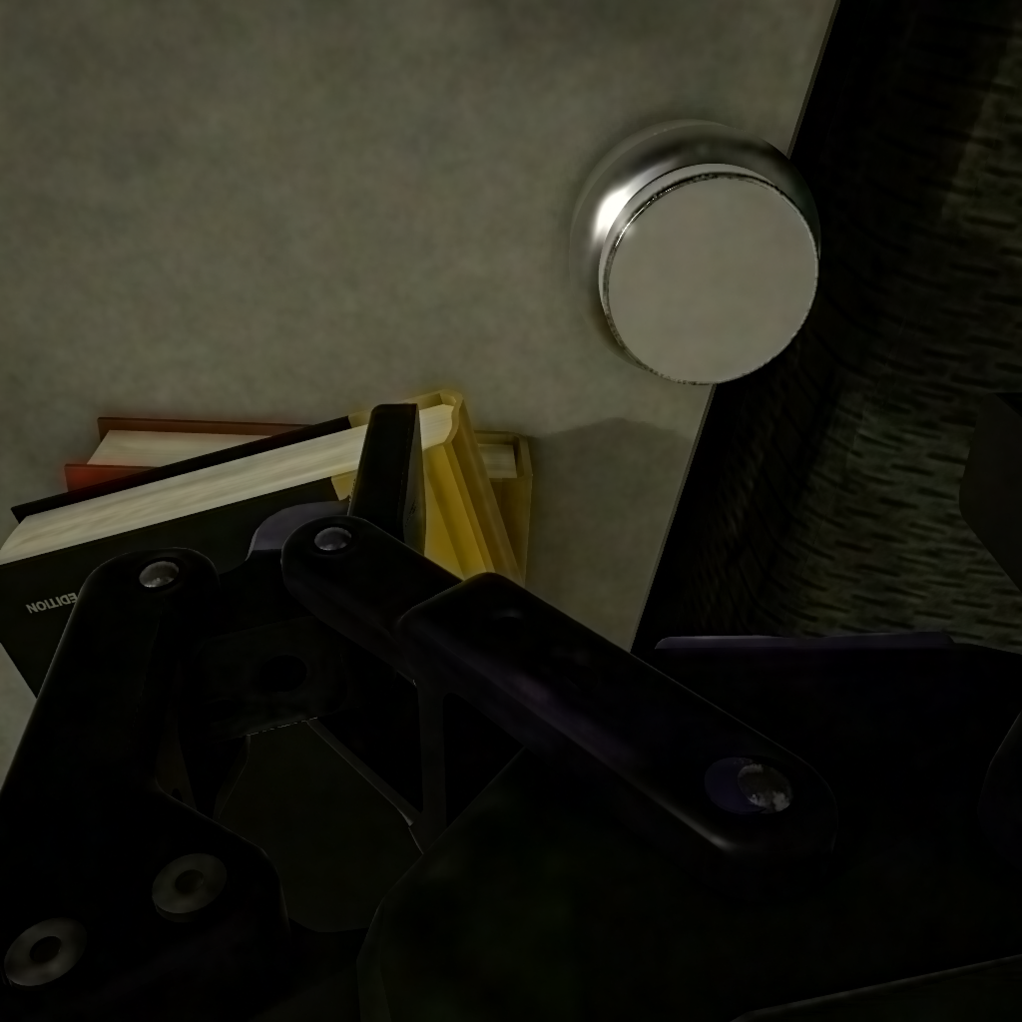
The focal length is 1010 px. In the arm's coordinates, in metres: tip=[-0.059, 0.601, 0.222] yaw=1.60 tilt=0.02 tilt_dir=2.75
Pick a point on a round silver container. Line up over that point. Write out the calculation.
Round silver container: pixel (719, 242)
Spot straight below the gripper: (596, 208)
Error right in the image ≈ 0.034 m
Error up in the image ≈ -0.006 m
Image right, in the arm's axes = (cos(yaw), sin(yaw)) = (cos(1.60), sin(1.60)) = (-0.029, 1.000)
Image up, in the arm's axes = (-sin(yaw), cos(yaw)) = (-1.000, -0.029)
Move = error right · image right + error up · image up = 0.034 · (-0.029, 1.000) + (-0.006) · (-1.000, -0.029) = (0.005, 0.034) m
Goal = tip + move = (-0.059, 0.601) + (0.005, 0.034) = (-0.054, 0.635) m
Length of the move = √(0.005² + 0.034²) = 0.034 m
Lined up before moving (within 0.02 m)? 0.034 ≥ 0.02, so no
